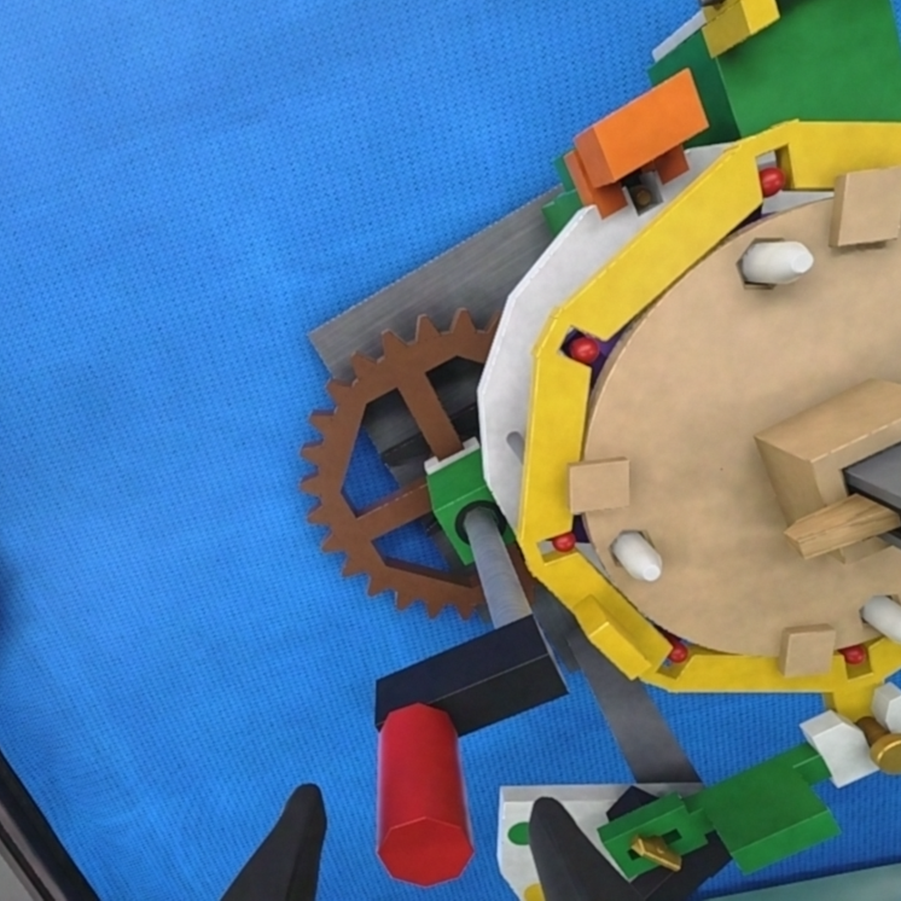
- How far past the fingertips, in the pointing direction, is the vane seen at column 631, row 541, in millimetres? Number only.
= 50
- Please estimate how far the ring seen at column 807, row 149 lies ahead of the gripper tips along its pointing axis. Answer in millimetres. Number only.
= 54
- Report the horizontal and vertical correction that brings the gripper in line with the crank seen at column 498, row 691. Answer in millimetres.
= 17 to the right and 10 up
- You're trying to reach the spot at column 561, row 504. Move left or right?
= right
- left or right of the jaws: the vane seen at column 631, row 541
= right
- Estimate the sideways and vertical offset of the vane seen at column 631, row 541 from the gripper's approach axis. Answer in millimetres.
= 53 to the right and 33 up
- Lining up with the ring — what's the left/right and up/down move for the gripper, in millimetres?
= 78 to the right and 120 up
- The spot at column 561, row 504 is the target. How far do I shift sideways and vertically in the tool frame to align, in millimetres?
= 36 to the right and 41 up
